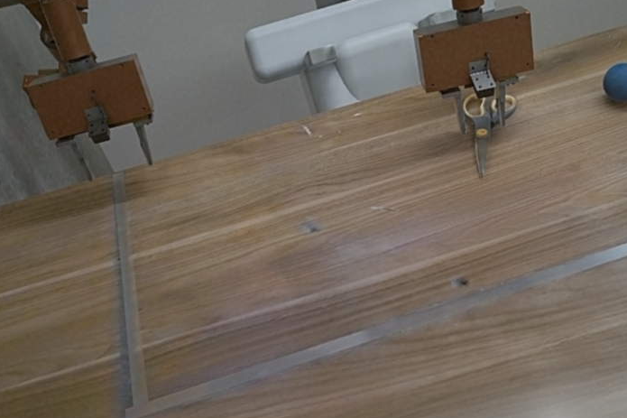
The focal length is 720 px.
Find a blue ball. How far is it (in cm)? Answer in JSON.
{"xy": [617, 87], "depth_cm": 105.8}
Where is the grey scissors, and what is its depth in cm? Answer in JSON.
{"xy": [484, 123], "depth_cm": 109.6}
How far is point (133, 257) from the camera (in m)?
1.034
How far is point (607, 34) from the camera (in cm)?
123.1
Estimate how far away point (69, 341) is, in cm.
93.7
